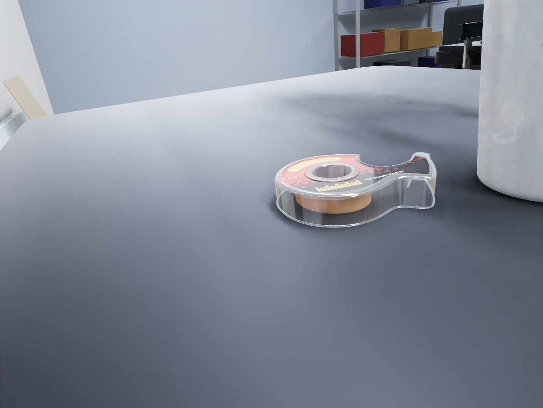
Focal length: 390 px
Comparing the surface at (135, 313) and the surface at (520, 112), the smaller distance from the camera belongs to the surface at (135, 313).
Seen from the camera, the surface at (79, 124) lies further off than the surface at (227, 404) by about 423 millimeters.
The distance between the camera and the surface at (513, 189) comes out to 200 millimeters.
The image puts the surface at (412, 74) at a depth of 666 millimeters.
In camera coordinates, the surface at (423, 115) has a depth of 389 millimeters.
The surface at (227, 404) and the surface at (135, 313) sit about 57 millimeters from each other.
